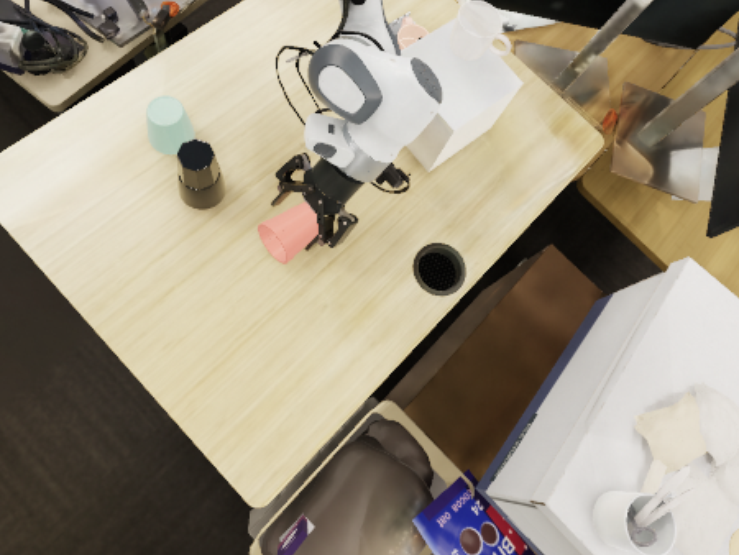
### Could you tell me how far apart the black cup seen at [197, 158] and the utensils seen at [646, 514] really are? A rough figure will do.
77 centimeters

### Could you tell me how far apart the teal cup seen at [166, 130] and the white cup seen at [485, 27] really are? A rough figure will do.
54 centimeters

### Does the width of the white cup seen at [485, 27] exceed 20 centimeters?
no

### Which object, the utensils seen at [646, 514] or the teal cup seen at [166, 130], has more distance to the camera?
the teal cup

### Would you mind estimating how wide the black cup seen at [197, 158] is? A rough figure will do.
7 centimeters

### What's the distance from my viewpoint to the black cup seen at [197, 158]? A rough figure will do.
91 centimeters

